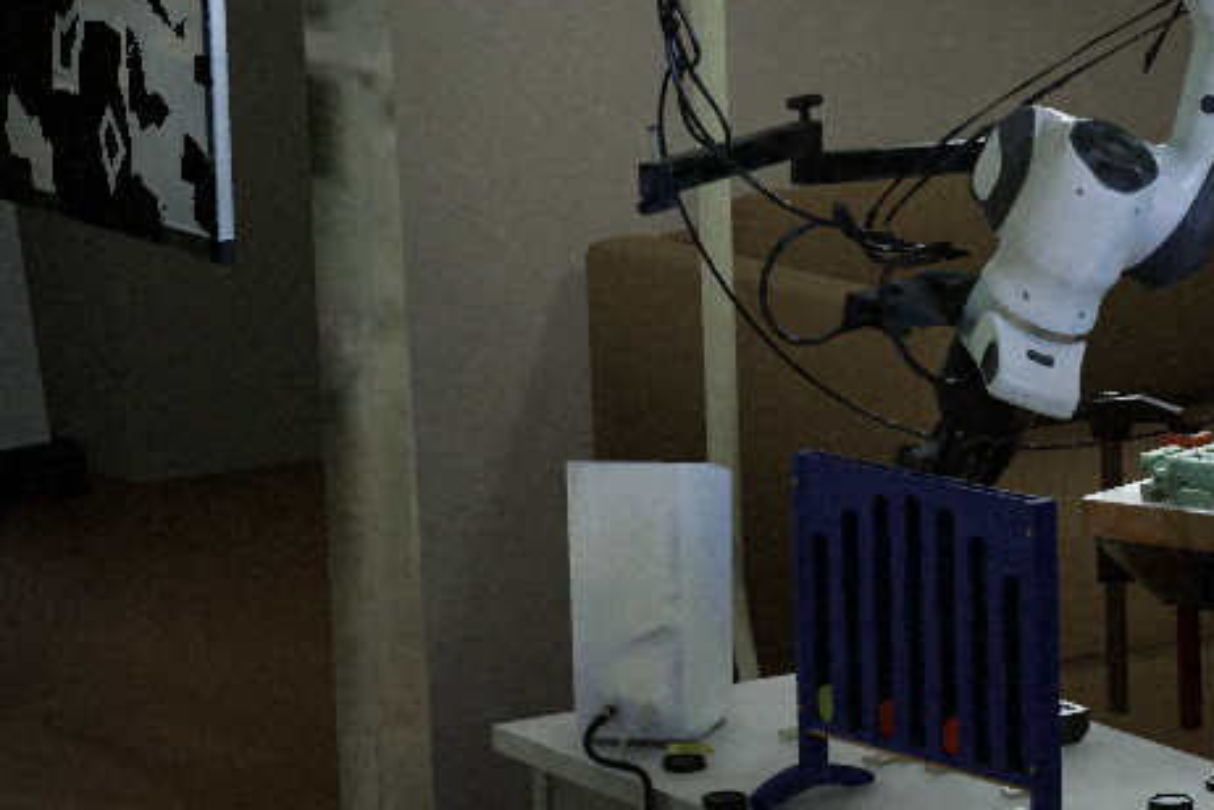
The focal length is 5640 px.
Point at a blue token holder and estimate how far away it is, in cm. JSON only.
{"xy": [871, 600], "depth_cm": 386.9}
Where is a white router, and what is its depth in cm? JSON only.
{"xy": [684, 643], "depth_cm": 408.2}
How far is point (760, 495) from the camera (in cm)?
601.4
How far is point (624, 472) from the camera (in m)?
4.07
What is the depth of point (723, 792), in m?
3.95
